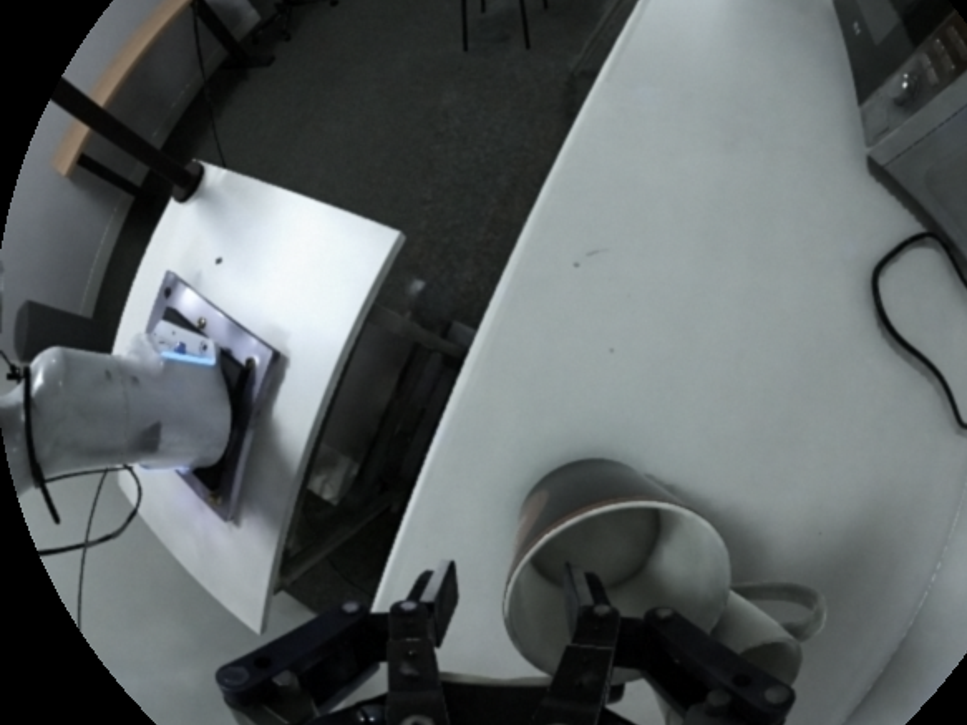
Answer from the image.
For the TCP to aim directly at point 637,228, the required in-plane correction is 7.7 cm to the right and 18.3 cm up.
In the end effector's own frame, reaching the black power cable takes a move of 33.4 cm to the right, 9.8 cm up and 4.7 cm forward.
Measured from the fingertips in the gripper frame, point 709,55 lies 17.6 cm to the right, 38.0 cm up and 6.7 cm forward.
The gap from the gripper tips to point 682,176 is around 26.2 cm.
The forward offset of point 637,228 from the gripper's fingertips along the gripper's pointing direction is 6.6 cm.
